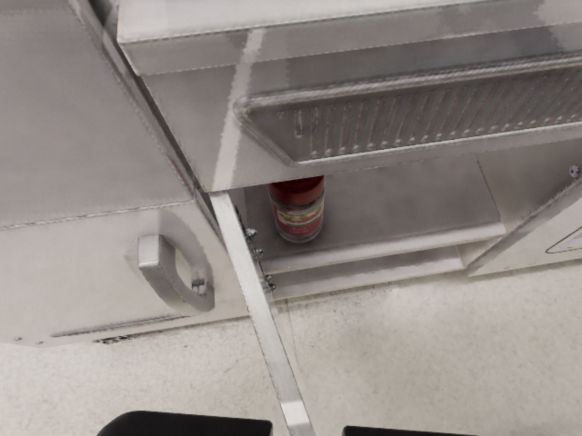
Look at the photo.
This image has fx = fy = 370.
What distance separates the white cabinet door at [245, 262] from the camera? Report lengths in cm. Answer: 15.7
Which is nearer in depth, the red container at [301, 224] or the point at [193, 381]? Answer: red container at [301, 224]
I want to know how far the white cabinet door at [245, 262] is from the red container at [301, 224]. Report lengths in cm. Answer: 13.6
Compare the point at [377, 351] with the point at [262, 302]: which one is closer to the camera? Answer: point at [262, 302]
How far do you reckon the point at [480, 136] is from the point at [377, 351]? Report lengths in cm. Answer: 40.4
How far is the point at [336, 351] from me, looking through this camera? Report lengths in cm. Answer: 49.6
What's the distance to the point at [235, 143] from the camera position? Report lengths in cm. Answer: 13.7
